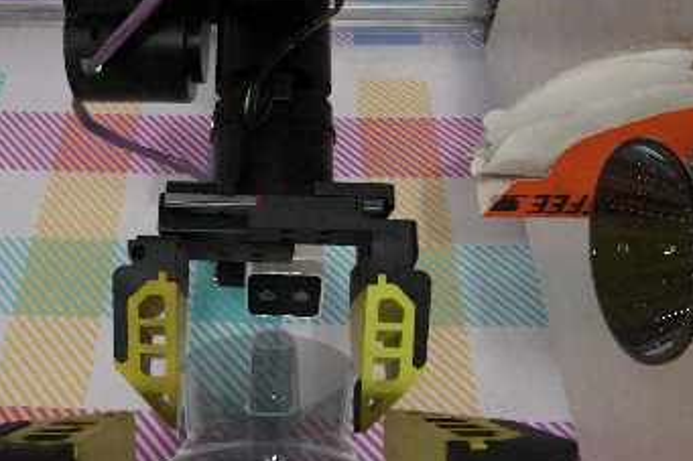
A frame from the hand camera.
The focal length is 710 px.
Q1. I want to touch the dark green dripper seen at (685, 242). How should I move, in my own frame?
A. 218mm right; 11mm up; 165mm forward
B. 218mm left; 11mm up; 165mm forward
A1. A.

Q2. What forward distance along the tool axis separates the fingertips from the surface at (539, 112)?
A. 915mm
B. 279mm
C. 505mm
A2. B.

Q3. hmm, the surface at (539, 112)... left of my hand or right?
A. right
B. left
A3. A.

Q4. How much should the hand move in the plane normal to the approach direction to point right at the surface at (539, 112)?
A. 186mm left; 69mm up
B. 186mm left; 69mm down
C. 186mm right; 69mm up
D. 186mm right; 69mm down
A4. C.

